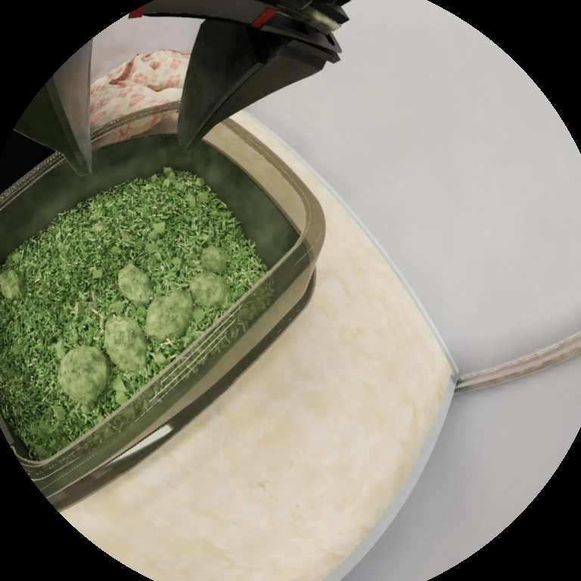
What's the range from the camera to the spot at (408, 257)? [centimeters] -> 37.1
What's the depth to the spot at (420, 487)? [centimeters] -> 22.5
Range to the spot at (92, 420)? [centimeters] -> 9.8
What's the camera's distance to the spot at (193, 509)? [centimeters] -> 10.6
Camera-to-spot at (470, 129) range? [centimeters] -> 18.6
Estimate how far from the lens the spot at (415, 439) is. [centimeters] -> 23.1
what is distance between the spot at (415, 439) and the spot at (92, 420)
[centimeters] -> 37.3
